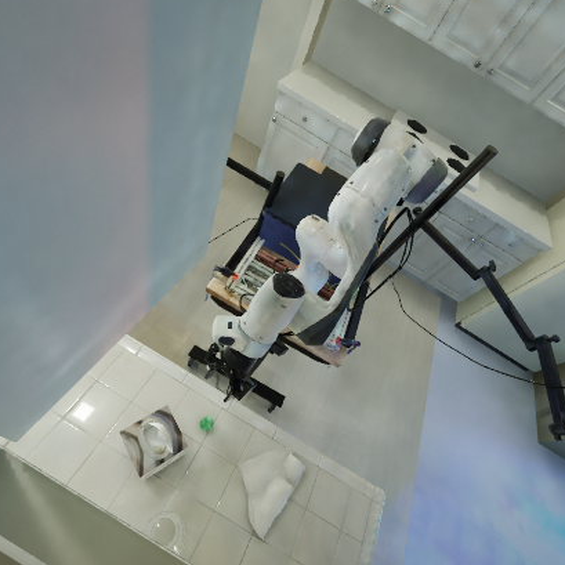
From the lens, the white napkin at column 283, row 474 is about 83.3cm away.
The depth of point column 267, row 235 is 135.6cm.
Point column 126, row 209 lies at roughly 28.4cm from the camera.
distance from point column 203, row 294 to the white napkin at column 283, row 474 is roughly 146.8cm
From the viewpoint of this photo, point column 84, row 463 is 70.2cm away.
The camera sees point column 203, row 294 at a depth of 211.7cm.
